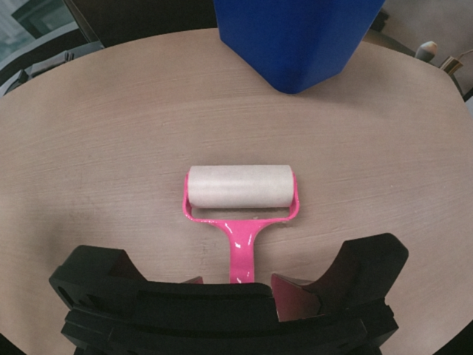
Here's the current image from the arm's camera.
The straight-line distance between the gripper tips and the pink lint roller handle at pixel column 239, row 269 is 1.7 centimetres.
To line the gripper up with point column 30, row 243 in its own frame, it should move 32.6 centimetres left and 4.5 centimetres down.
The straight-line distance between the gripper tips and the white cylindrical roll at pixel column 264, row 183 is 8.8 centimetres.
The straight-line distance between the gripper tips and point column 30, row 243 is 33.3 centimetres.
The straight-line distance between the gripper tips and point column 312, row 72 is 25.1 centimetres.
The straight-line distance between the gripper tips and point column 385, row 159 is 25.3 centimetres.
